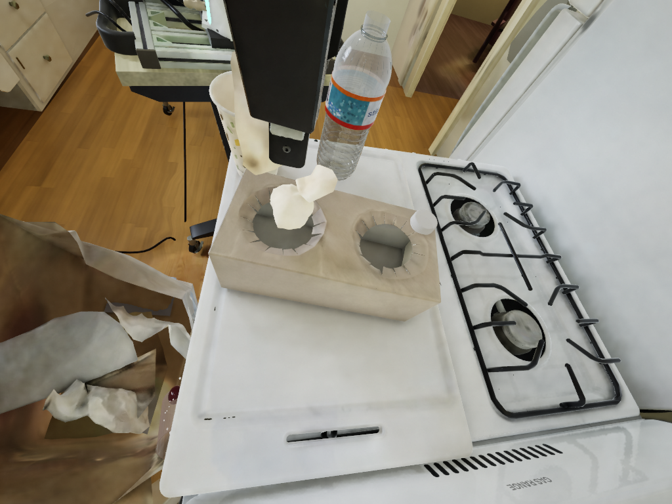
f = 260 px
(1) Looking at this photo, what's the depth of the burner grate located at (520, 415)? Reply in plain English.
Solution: Somewhere near 32.8 centimeters.
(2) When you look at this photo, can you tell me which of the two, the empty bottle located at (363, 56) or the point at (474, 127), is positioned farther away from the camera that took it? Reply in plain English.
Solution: It's the point at (474, 127).
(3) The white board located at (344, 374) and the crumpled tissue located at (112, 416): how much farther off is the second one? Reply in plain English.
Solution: The crumpled tissue located at (112, 416) is 9.0 centimeters farther back.
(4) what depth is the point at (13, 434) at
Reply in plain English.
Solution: I'd estimate 41.3 centimeters.
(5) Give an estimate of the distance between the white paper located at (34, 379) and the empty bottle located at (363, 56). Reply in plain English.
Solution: 57.7 centimeters
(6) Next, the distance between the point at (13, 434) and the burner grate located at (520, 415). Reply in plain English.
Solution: 76.7 centimeters
